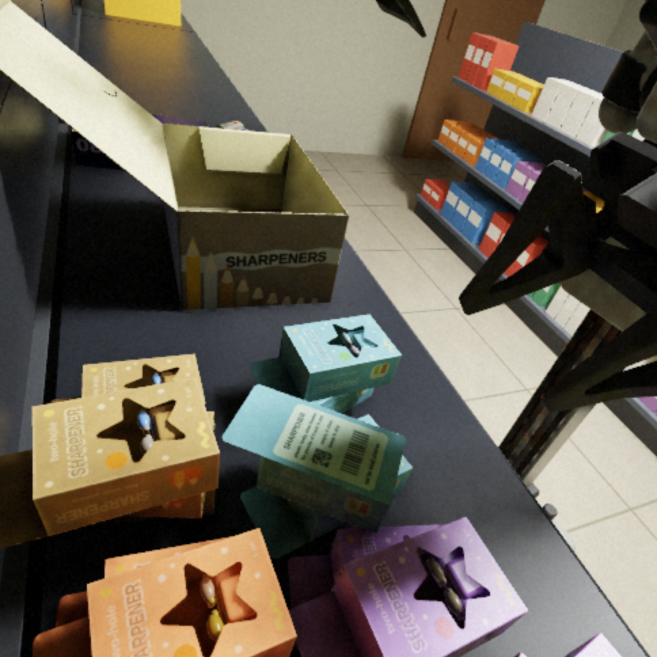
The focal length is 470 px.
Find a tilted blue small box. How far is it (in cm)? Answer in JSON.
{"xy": [321, 458], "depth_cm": 26.7}
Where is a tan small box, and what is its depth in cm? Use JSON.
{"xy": [102, 436], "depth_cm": 25.1}
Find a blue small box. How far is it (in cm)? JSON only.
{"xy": [312, 352], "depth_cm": 33.5}
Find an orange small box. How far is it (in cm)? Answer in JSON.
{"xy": [198, 622], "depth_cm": 22.1}
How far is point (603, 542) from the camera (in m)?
1.57
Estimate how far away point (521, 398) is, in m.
2.05
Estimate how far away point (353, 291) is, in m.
0.52
